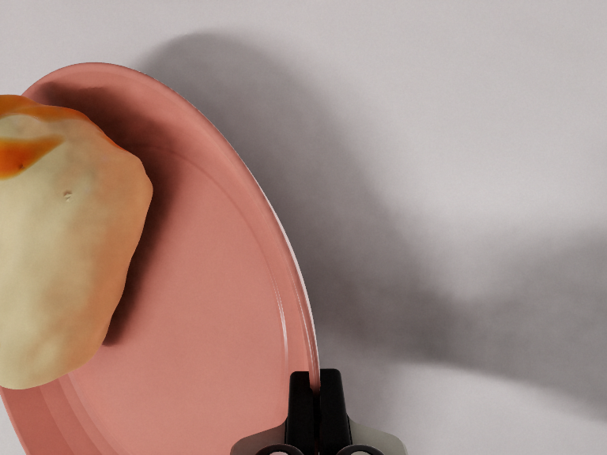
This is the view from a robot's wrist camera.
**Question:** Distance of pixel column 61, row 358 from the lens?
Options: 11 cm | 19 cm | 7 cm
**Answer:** 19 cm

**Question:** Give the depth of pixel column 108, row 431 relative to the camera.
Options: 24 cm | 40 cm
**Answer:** 24 cm

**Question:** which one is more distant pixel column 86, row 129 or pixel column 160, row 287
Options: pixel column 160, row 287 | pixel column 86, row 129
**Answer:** pixel column 160, row 287

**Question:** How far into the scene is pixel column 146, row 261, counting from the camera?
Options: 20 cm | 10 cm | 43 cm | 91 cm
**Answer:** 20 cm

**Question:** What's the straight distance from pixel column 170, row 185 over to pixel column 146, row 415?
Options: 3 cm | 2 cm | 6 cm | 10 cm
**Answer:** 10 cm

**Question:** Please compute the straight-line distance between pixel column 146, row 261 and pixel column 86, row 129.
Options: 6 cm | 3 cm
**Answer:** 6 cm

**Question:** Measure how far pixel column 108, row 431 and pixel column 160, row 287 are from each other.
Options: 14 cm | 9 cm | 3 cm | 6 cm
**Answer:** 9 cm

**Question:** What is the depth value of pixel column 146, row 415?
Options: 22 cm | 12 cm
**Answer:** 22 cm

